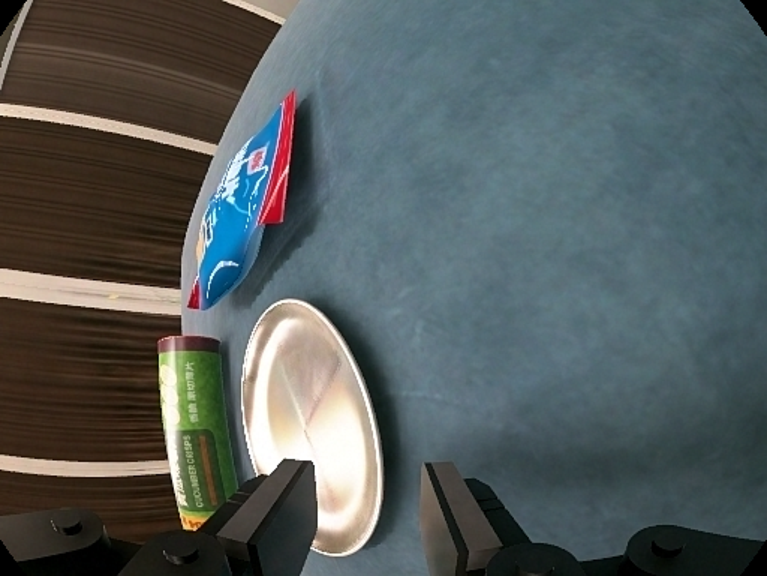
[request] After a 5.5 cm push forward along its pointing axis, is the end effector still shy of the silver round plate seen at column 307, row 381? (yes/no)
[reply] yes
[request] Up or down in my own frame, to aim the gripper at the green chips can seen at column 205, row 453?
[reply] Shift down.
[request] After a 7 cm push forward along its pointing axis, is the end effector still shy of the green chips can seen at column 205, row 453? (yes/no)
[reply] yes
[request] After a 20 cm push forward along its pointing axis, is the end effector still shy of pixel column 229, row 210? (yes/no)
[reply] no
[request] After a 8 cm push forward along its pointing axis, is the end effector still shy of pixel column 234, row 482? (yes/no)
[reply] yes
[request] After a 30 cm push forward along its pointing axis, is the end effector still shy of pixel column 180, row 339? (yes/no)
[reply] no
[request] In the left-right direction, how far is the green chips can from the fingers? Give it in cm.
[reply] 14.9 cm to the left or so.
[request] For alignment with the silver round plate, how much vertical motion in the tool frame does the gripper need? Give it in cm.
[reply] 1.4 cm up relative to the gripper axis.
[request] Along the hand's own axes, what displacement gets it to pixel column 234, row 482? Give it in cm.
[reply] It's 13.4 cm to the left, 10.6 cm down and 18.6 cm forward in the gripper's frame.
